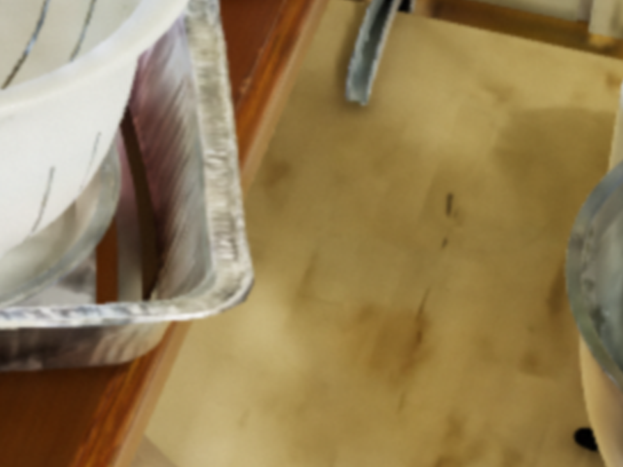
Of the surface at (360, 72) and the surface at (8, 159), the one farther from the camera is the surface at (360, 72).
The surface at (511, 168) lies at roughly 1.76 m from the camera.
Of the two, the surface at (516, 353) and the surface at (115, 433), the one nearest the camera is the surface at (115, 433).
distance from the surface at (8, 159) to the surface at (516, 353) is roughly 0.41 m
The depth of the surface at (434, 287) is 1.68 m.
